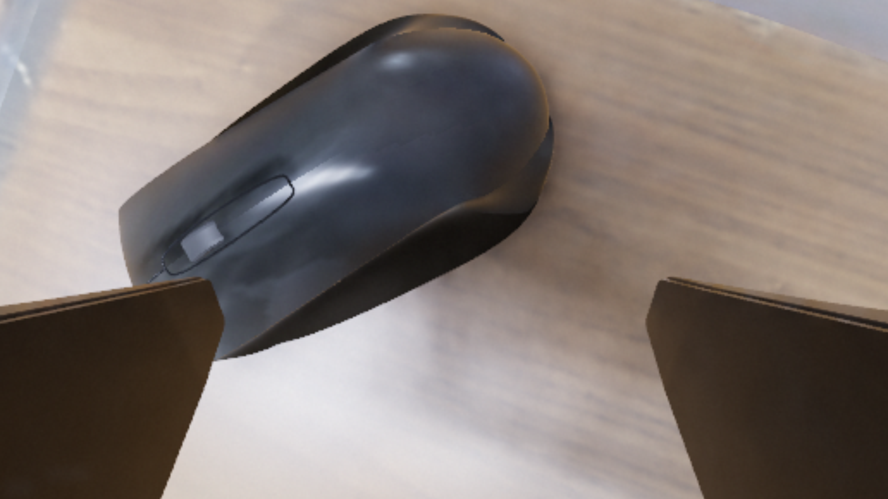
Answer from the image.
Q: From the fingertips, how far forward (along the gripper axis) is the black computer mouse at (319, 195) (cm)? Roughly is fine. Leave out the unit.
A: 3
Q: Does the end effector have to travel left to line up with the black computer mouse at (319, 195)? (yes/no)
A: yes
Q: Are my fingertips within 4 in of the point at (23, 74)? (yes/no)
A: no
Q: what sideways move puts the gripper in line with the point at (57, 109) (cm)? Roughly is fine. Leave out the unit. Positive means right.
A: -11
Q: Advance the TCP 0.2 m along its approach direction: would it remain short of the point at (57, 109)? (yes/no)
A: no
